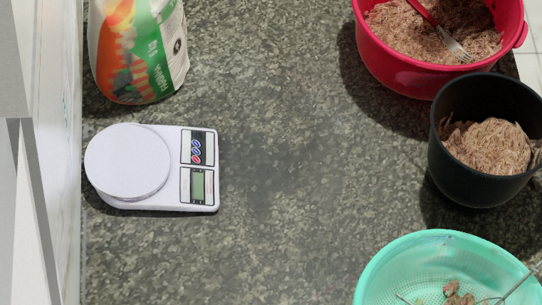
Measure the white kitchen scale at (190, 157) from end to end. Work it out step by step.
Real size ≈ 21.8 cm
Endpoints: (84, 164), (218, 169)
Size in pixels = √((218 − 84)² + (169 − 164)²) = 134 px
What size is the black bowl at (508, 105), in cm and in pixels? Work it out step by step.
Real size ≈ 23.0 cm
Endpoints: (433, 189), (529, 87)
Size in pixels = √((529 − 433)² + (189 − 87)²) = 140 px
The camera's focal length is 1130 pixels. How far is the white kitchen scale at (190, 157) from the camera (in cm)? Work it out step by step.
Distance from the camera = focal length × real size / size in pixels = 1130 × 21.8 / 134 = 183.8 cm
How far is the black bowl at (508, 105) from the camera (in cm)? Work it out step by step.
Distance from the camera = focal length × real size / size in pixels = 1130 × 23.0 / 140 = 185.6 cm
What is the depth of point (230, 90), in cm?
196.4
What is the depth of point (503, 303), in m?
1.73
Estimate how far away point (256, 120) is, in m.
1.93
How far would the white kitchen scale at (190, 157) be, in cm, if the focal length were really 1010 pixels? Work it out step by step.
Distance from the camera = focal length × real size / size in pixels = 1010 × 21.8 / 134 = 164.3 cm
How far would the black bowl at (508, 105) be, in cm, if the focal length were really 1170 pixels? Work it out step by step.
Distance from the camera = focal length × real size / size in pixels = 1170 × 23.0 / 140 = 192.2 cm
